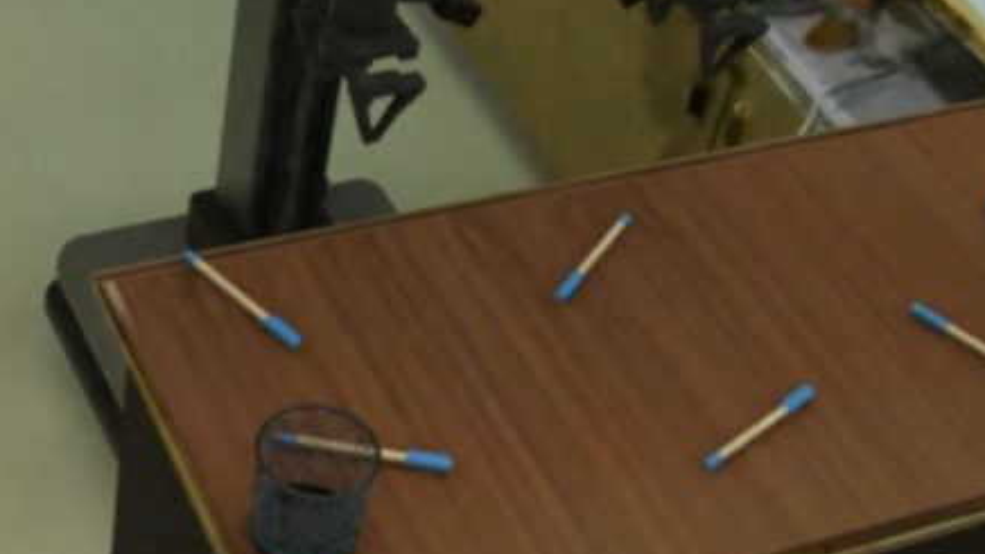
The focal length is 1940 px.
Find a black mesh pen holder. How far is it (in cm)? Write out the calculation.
Position in the image: (301, 543)
Opposite edges: (253, 485), (370, 494)
Size in the image = √((370 − 253)² + (494 − 485)²) = 117 px
Actual size ≈ 8.6 cm
Depth = focal length × actual size ÷ size in the image = 1940 × 8.6 ÷ 117 = 142.6 cm
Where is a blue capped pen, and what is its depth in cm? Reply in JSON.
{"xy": [290, 340], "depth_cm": 161.2}
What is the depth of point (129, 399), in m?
1.719
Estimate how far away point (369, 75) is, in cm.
162.4
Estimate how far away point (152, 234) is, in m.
2.514
